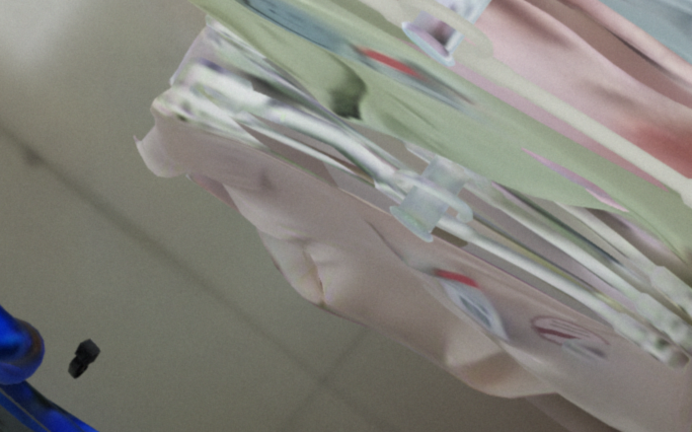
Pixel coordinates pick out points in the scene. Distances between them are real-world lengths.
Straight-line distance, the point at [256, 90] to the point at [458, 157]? I'd say 0.7 feet.
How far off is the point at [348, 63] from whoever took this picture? Around 5.4 feet.
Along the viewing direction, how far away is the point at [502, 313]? I'd estimate 6.2 feet.
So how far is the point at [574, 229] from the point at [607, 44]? It comes to 1.1 feet.
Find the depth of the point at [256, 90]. Around 6.1 feet.
